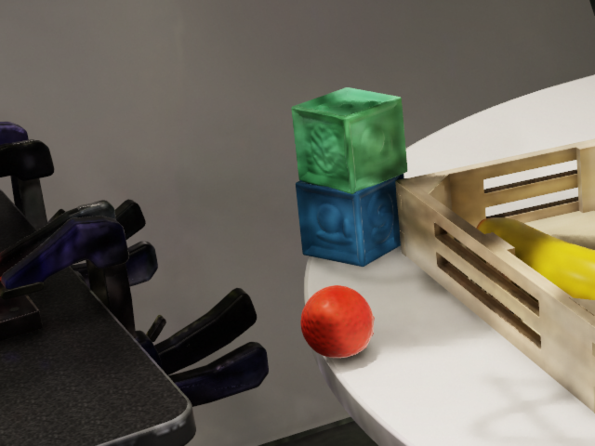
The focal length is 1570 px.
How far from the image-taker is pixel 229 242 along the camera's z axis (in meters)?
2.27

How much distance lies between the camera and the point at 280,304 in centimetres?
233.2

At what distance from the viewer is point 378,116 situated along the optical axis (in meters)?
1.05

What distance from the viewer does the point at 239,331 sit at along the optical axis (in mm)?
1051

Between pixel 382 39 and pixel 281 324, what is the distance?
0.45 m

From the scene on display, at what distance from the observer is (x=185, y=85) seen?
2173 millimetres

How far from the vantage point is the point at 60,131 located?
2.12 meters

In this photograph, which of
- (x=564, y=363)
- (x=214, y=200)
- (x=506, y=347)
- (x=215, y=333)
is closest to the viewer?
(x=564, y=363)

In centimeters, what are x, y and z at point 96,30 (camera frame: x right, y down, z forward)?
(-26.8, -25.7, 209.8)

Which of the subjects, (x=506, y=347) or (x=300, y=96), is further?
(x=300, y=96)

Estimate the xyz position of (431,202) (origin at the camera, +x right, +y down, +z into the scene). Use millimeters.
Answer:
(87, -14, 1017)

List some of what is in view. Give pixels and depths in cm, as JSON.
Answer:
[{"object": "green block", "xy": [343, 130], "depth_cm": 103.9}]

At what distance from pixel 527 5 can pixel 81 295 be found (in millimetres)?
1486

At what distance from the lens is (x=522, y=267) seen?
35.44 inches

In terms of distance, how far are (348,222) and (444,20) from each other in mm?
1303

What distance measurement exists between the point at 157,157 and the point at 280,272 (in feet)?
0.89

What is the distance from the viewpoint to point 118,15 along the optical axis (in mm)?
2105

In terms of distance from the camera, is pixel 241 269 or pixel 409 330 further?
pixel 241 269
